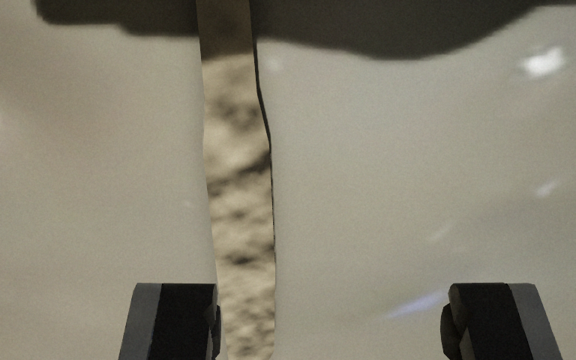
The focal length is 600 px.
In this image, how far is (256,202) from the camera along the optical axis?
0.25 meters

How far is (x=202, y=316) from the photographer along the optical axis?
0.341 feet

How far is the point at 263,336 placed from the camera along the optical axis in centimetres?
33.7

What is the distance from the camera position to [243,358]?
352 millimetres

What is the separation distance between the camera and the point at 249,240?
268 millimetres

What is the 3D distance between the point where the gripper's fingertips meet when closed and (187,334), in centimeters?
3.0

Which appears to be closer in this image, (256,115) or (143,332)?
(143,332)

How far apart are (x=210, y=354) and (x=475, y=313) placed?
4.7 cm

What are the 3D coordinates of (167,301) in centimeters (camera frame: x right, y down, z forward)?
(-2.1, 2.2, 10.6)

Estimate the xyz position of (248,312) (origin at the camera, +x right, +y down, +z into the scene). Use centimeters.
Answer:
(-2.1, 6.9, 31.4)

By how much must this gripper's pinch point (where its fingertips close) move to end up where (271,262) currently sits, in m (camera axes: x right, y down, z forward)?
(-0.017, 0.016, 0.167)

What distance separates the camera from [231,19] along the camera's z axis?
7.20 inches

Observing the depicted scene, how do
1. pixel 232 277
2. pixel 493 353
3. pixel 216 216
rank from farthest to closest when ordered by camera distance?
pixel 232 277 > pixel 216 216 > pixel 493 353

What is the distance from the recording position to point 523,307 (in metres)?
0.10

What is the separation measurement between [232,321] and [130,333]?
8.73 inches

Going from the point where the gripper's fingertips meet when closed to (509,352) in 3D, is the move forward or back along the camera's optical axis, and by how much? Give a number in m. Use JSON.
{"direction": "back", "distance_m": 0.019}

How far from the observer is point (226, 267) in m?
0.28

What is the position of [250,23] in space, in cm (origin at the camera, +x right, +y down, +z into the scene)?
(-1.2, -4.9, 18.6)

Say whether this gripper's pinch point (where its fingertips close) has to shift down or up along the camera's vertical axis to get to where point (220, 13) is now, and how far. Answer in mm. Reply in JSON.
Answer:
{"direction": "up", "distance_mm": 73}

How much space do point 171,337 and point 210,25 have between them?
10.9cm

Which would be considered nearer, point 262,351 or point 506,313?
point 506,313

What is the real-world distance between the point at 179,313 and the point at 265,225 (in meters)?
0.16

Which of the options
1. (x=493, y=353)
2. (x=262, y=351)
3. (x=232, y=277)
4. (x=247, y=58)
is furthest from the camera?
(x=262, y=351)

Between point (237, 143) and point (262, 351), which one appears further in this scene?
point (262, 351)

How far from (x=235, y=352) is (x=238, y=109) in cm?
18.3

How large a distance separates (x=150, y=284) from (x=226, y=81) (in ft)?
0.34

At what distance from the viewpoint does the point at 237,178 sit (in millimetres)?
236
